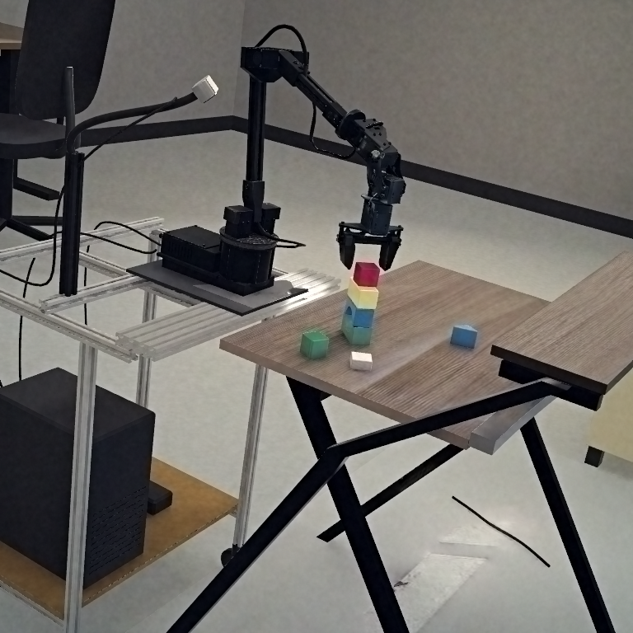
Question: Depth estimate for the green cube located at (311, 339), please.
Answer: 5 feet.

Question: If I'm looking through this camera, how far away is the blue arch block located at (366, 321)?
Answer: 5 feet.

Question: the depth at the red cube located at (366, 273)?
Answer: 5 feet.

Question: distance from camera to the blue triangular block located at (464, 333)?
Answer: 5 feet.

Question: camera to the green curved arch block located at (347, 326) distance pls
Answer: 5 feet.

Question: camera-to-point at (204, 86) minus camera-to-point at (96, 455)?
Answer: -1 foot.

